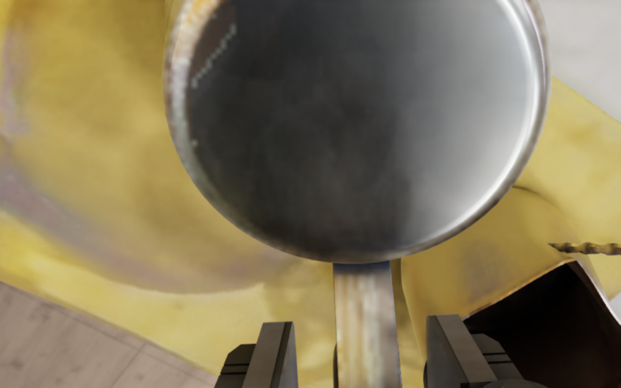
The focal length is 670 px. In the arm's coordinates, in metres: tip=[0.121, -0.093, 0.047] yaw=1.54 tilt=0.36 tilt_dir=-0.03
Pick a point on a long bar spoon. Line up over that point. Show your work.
Long bar spoon: pixel (603, 249)
Spot straight below the gripper: (357, 303)
Gap right in the picture ≈ 0.074 m
Gap up in the picture ≈ -0.010 m, ignoring height (the point only appears above the landing spot because of the viewpoint)
Picture right, in the arm's axes = (cos(yaw), sin(yaw)) = (cos(1.54), sin(1.54)) = (0.031, 1.000)
Picture up, in the arm's axes = (-sin(yaw), cos(yaw)) = (-1.000, 0.031)
Move = gap right * picture right + gap up * picture up = 0.074 * (0.031, 1.000) + (-0.010) * (-1.000, 0.031) = (0.012, 0.074) m
Goal = tip + move = (0.121, -0.093) + (0.012, 0.074) = (0.133, -0.019) m
Length of the move = sqrt(0.012^2 + 0.074^2) = 0.075 m
Lined up to begin with (within 0.02 m)? 0.075 >= 0.02, so no
